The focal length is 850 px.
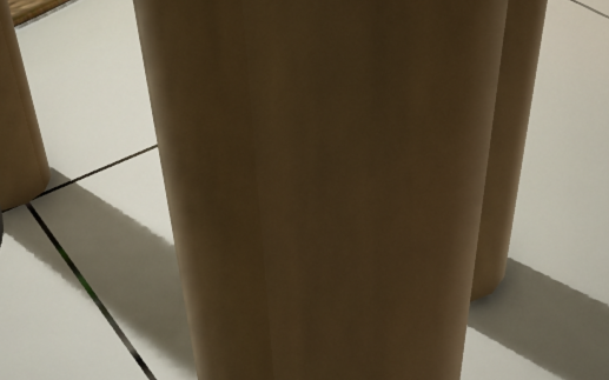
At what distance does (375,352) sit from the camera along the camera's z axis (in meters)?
0.141

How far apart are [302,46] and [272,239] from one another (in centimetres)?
3.2

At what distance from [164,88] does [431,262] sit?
0.049m

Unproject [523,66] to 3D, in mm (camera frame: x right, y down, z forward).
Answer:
(87, -49, 346)

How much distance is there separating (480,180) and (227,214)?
0.041m

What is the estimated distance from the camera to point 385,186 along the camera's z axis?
12.0 cm

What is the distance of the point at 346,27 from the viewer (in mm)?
104

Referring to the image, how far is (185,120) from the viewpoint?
0.397ft

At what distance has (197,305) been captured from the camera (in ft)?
0.495

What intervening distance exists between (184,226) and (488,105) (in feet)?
0.171

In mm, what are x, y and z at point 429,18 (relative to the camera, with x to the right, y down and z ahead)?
(15, -21, 107)

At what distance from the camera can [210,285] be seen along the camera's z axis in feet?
0.461

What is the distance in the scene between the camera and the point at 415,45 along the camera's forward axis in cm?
10.8

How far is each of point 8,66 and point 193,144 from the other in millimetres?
357

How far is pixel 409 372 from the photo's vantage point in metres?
0.148

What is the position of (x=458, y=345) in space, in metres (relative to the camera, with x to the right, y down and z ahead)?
(0.029, 0.029, 0.160)

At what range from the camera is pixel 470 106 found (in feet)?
0.401
